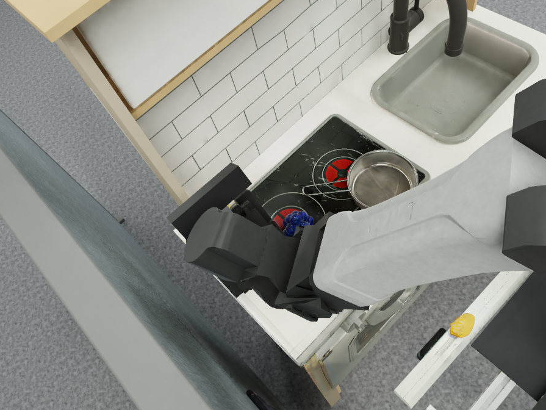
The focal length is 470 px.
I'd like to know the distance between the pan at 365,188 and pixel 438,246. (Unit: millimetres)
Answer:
435 mm
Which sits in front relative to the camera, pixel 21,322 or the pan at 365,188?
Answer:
the pan at 365,188
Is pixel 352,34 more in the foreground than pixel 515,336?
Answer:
no
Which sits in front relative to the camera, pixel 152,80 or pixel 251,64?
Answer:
pixel 152,80
